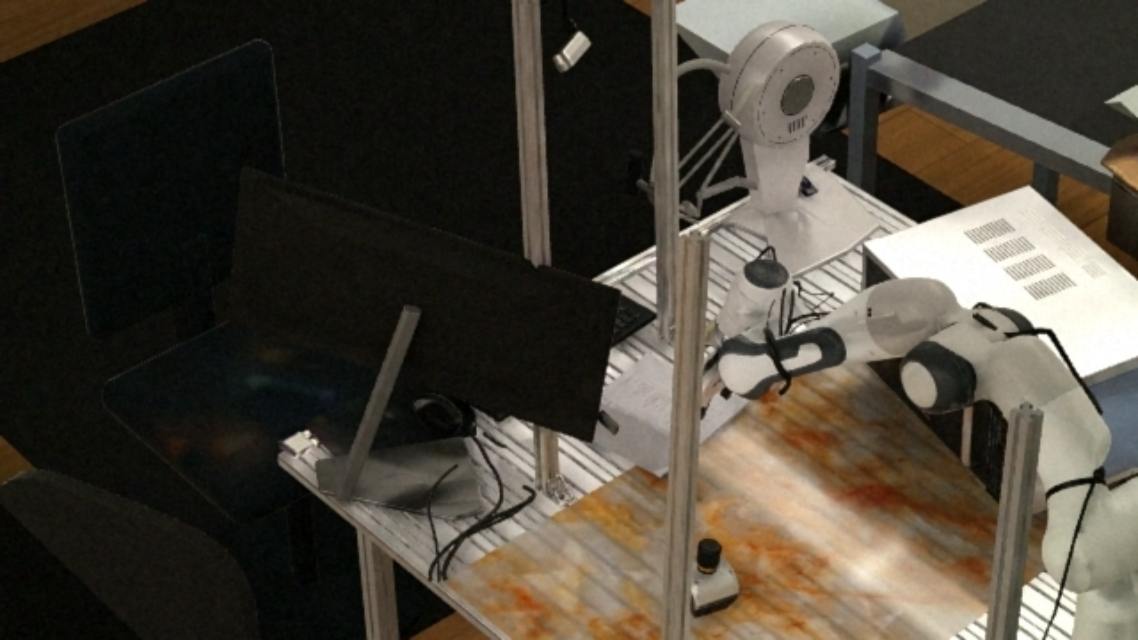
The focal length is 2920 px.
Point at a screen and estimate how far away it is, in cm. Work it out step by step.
Position in the image: (427, 322)
Opposite edges: (227, 312), (595, 433)
Apparent span = sqrt((595 - 227)^2 + (433 - 312)^2) = 387 px
Real span: about 61.2 cm
Distance = focal length * real span / apparent span = 2920 * 61.2 / 387 = 461.8 cm
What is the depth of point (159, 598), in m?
4.03
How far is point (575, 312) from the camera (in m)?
4.32
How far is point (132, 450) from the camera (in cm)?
581.3
